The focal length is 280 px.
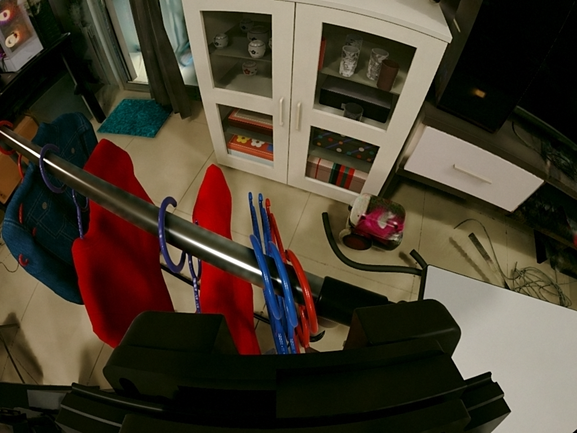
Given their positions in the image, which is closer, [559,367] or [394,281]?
[559,367]

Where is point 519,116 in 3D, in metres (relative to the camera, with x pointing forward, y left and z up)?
(0.822, -0.967, 0.416)

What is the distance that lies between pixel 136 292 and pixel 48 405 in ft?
0.91

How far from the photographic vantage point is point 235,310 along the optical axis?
438 millimetres

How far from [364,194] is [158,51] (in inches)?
50.26

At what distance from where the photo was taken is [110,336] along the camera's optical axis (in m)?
0.28

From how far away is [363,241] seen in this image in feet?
3.70

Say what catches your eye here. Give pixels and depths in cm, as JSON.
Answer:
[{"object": "purple hanger", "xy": [47, 147], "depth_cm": 23.8}, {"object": "vacuum", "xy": [365, 210], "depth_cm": 105.3}, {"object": "door mat", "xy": [149, 122], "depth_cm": 158.6}]

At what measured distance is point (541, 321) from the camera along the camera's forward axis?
0.34 m

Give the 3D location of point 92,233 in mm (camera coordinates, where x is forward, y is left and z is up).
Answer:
(320, 275, -23)

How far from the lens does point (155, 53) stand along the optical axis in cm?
122.8

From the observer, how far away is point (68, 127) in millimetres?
458

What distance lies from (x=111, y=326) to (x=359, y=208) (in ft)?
3.10

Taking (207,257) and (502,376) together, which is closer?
(207,257)

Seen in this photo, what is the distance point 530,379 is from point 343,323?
46.2 centimetres

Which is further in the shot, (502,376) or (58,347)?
(58,347)

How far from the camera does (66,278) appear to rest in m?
0.41

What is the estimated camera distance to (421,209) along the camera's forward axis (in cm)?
134.6
